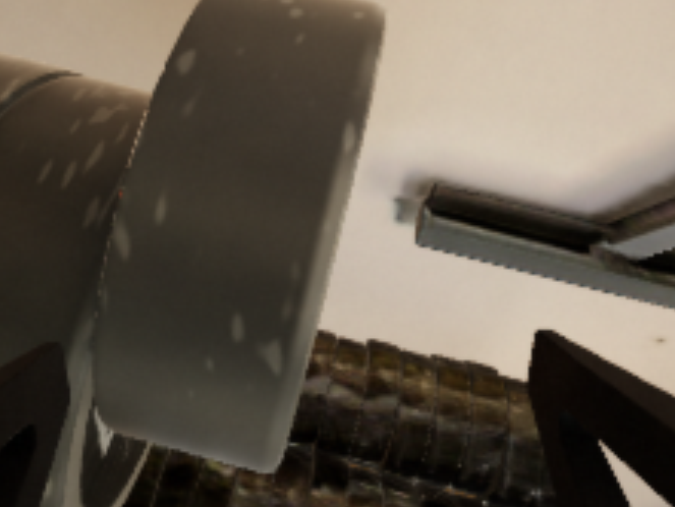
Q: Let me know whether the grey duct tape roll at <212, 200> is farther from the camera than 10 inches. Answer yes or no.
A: no
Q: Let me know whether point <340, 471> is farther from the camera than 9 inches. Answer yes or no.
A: yes
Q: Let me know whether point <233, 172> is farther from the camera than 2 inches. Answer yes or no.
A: yes
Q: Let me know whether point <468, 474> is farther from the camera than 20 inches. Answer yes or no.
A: no
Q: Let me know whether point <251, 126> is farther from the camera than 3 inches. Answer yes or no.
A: yes
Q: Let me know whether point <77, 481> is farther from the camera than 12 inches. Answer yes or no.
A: no
